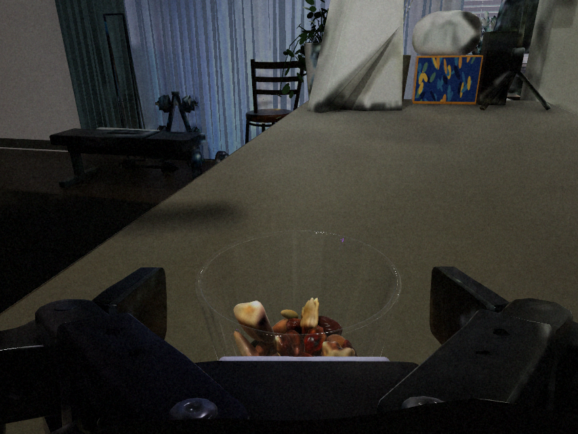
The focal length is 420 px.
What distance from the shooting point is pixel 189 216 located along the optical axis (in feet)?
1.38

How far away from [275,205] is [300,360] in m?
0.38

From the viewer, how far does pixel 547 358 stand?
0.06 meters

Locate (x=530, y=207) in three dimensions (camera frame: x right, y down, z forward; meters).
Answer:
(0.247, -0.010, 0.431)

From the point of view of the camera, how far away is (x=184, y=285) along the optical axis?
30.2 cm

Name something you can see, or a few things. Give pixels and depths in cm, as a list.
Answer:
- tall white block [368,28]: 92.0 cm
- black stand [513,71]: 99.0 cm

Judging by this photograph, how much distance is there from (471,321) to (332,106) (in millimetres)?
987

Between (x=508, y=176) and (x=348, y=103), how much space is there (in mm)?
571

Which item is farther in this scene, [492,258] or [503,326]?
[492,258]

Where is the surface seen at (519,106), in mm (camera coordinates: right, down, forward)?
(580, -279, 1057)

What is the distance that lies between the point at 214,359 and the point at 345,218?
0.713 feet

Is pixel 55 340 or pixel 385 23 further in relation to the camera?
pixel 385 23

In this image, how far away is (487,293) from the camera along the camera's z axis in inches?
4.12

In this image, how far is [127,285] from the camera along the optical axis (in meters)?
0.11

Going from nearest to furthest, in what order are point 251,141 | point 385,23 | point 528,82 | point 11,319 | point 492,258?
1. point 11,319
2. point 492,258
3. point 251,141
4. point 385,23
5. point 528,82

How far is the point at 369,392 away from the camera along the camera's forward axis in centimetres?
6.0

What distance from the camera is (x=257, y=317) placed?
0.561 feet

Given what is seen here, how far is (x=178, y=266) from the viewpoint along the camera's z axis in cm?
32.7
